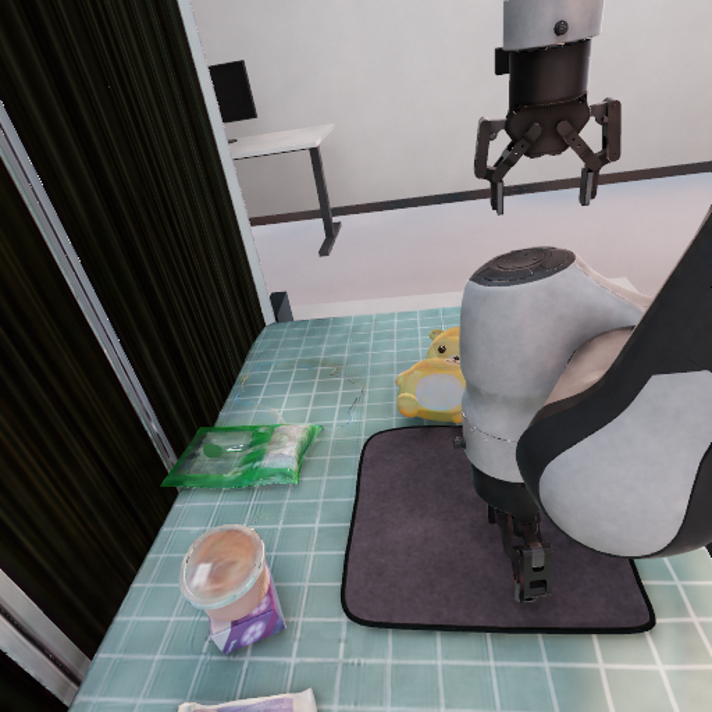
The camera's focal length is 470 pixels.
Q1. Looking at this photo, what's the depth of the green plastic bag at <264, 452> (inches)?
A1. 27.2

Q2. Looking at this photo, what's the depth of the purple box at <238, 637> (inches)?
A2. 18.6

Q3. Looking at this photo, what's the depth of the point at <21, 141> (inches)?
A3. 29.1

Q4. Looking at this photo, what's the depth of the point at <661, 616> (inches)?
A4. 17.8

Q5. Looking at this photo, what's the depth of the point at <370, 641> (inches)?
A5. 18.6

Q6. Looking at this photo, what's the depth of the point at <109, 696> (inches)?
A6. 18.4

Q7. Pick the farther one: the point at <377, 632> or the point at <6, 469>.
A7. point at <6, 469>

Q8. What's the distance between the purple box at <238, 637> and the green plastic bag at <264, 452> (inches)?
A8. 10.2

